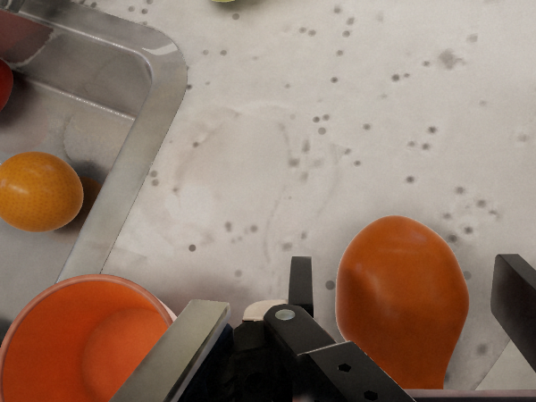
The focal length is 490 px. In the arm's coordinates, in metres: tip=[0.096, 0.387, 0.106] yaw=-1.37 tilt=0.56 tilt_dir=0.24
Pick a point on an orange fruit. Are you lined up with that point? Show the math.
Orange fruit: pixel (26, 199)
Going straight down, the gripper lands at: (390, 277)
Gap right in the picture ≈ -0.168 m
Gap up in the picture ≈ 0.042 m
Picture right, in the arm's axes = (cos(yaw), sin(yaw)) = (cos(-1.37), sin(-1.37)) = (0.199, -0.980)
Picture up, in the arm's axes = (-sin(yaw), cos(yaw)) = (0.980, 0.199)
Move = gap right × picture right + gap up × picture up = -0.168 × (0.199, -0.980) + 0.042 × (0.980, 0.199) = (0.008, 0.173) m
Goal = tip + move = (0.096, 0.387) + (0.008, 0.173) = (0.104, 0.560) m
Length of the move = √(0.008² + 0.173²) = 0.173 m
Lined up (within 0.02 m)? 0.173 ≥ 0.02, so no
